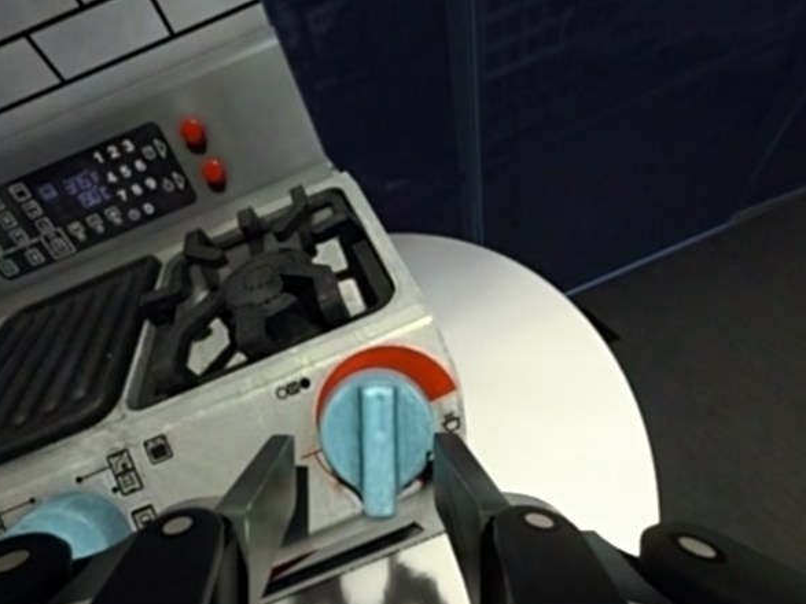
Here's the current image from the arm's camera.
My fingers reach pixel (393, 603) once I move 3.1 cm right, 27.0 cm down and 25.2 cm forward.
To bring the fingertips to pixel (253, 416), the gripper must move 4.0 cm left, 0.7 cm up and 2.3 cm forward.
The straight-line distance between the gripper tips and pixel (512, 391) is 43.0 cm.
